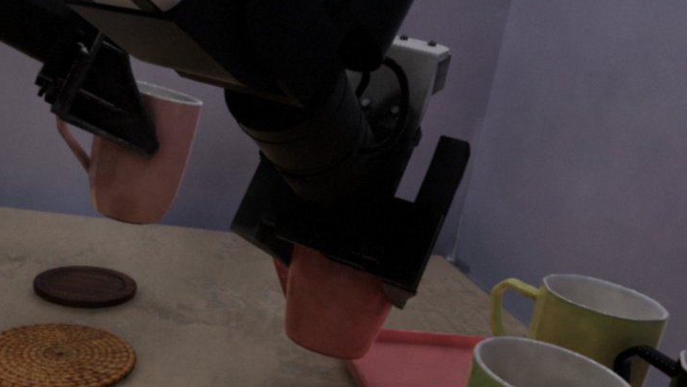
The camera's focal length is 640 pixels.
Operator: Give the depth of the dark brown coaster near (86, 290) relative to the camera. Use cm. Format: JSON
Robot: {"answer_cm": 56.9}
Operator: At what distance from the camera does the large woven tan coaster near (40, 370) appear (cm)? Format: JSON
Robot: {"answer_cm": 42.5}
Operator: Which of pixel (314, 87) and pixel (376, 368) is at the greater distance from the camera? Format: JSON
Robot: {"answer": "pixel (376, 368)"}
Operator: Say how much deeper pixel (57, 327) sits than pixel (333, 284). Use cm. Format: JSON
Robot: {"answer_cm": 6.9}
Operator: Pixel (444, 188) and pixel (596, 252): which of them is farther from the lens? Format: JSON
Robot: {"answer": "pixel (596, 252)"}
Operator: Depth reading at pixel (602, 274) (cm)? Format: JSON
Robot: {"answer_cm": 66.8}
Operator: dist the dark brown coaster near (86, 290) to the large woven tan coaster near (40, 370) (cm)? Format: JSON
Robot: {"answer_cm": 15.0}
